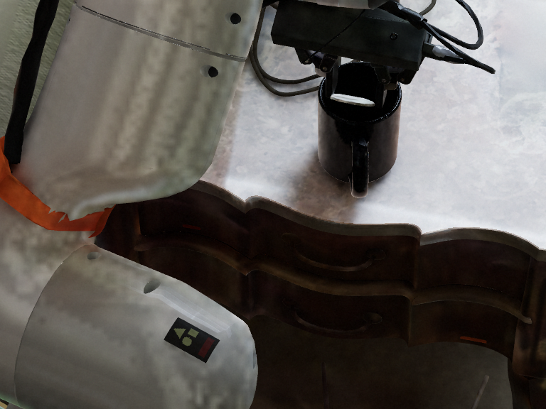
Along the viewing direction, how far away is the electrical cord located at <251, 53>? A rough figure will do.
About 2.1 m

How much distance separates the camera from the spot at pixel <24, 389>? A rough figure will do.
About 1.2 m

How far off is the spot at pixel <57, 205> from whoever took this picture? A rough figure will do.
About 1.2 m

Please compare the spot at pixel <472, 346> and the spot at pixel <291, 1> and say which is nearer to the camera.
The spot at pixel <291, 1>

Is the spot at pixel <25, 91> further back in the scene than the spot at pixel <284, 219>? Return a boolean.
False

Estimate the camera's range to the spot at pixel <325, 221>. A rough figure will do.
About 1.9 m

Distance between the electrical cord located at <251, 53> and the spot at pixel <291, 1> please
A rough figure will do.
About 0.3 m

